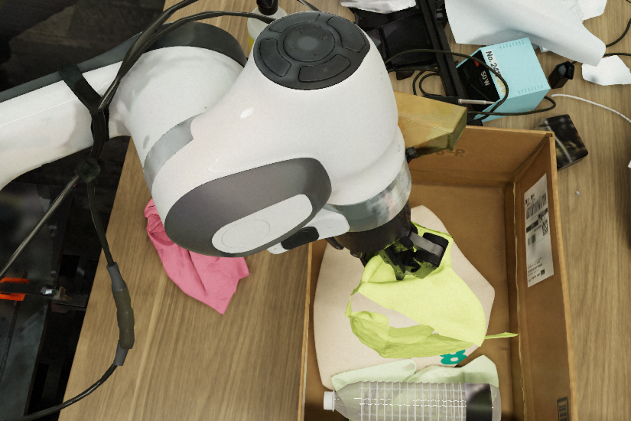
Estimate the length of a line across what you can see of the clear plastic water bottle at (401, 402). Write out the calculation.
Physical size ≈ 26.4 cm
Edge pixels: (323, 400), (500, 405)
Size in the image = √((500 - 323)² + (405 - 400)²) = 177 px
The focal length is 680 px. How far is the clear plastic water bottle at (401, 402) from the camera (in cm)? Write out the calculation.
Depth = focal length · physical size / size in the image = 680 · 26.4 / 177 = 101.4 cm
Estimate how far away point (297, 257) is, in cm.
118.4
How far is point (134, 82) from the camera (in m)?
0.47
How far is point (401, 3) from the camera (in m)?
1.34
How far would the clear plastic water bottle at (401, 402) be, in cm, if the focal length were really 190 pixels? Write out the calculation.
Depth = focal length · physical size / size in the image = 190 · 26.4 / 177 = 28.3 cm
